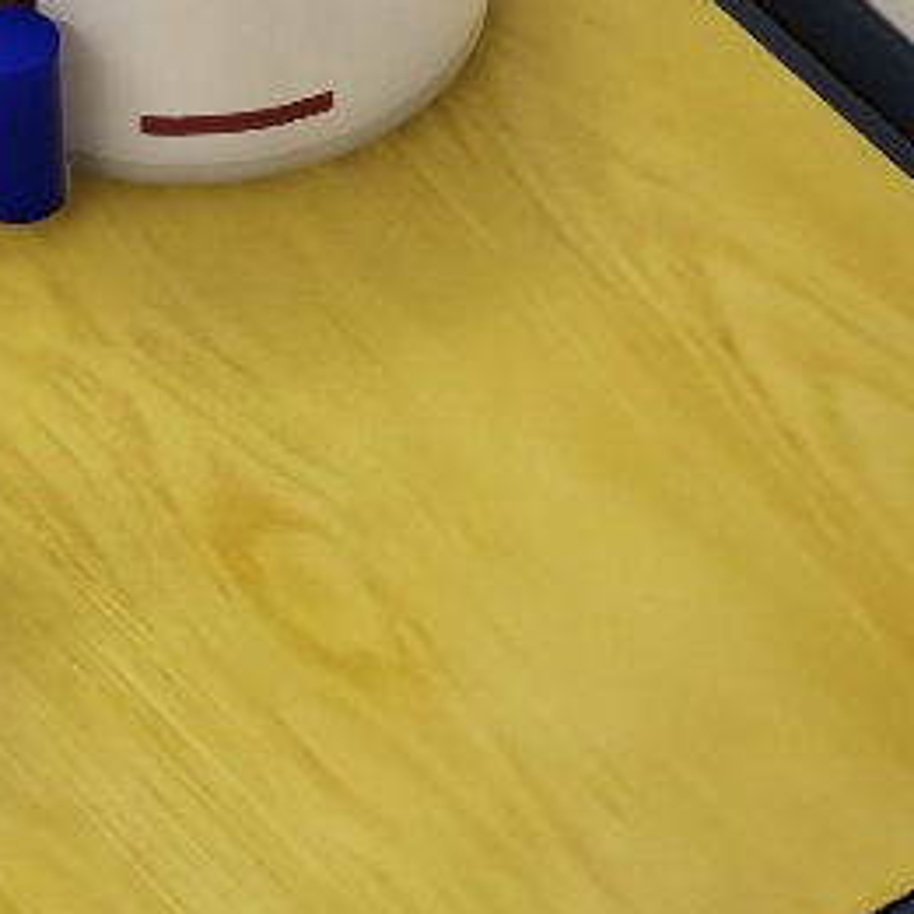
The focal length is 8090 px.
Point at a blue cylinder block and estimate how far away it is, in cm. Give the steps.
Pixel: (22, 54)
Edges: (8, 7), (21, 223)
Size in pixels = sqrt((21 - 8)**2 + (223 - 7)**2) = 216 px
Real size ~ 6.4 cm
Distance from the camera = focal length * real size / size in pixels = 8090 * 6.4 / 216 = 239.7 cm
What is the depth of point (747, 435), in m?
2.223
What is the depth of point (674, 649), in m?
2.165
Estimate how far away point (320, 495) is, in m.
2.218
